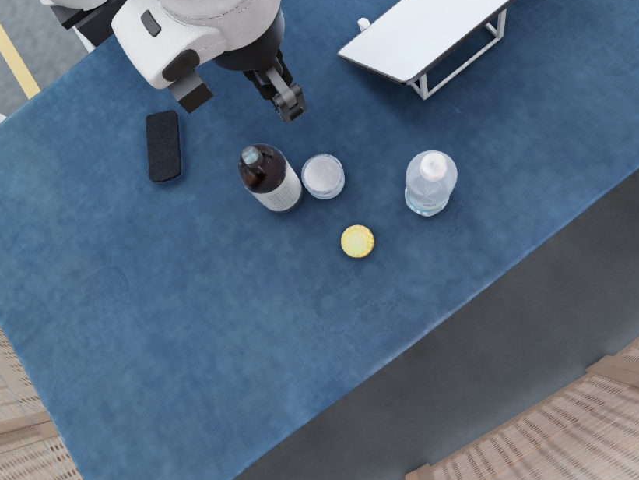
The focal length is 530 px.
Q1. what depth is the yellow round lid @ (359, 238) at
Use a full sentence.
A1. In camera coordinates, the yellow round lid @ (359, 238) has a depth of 78.0 centimeters.

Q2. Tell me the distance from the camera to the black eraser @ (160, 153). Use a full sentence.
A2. The black eraser @ (160, 153) lies at roughly 82.9 centimeters from the camera.

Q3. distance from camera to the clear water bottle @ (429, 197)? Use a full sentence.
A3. The range from the camera to the clear water bottle @ (429, 197) is 65.6 centimeters.

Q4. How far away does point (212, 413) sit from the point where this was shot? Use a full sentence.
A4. Relative to the camera, point (212, 413) sits at a depth of 77.7 centimeters.

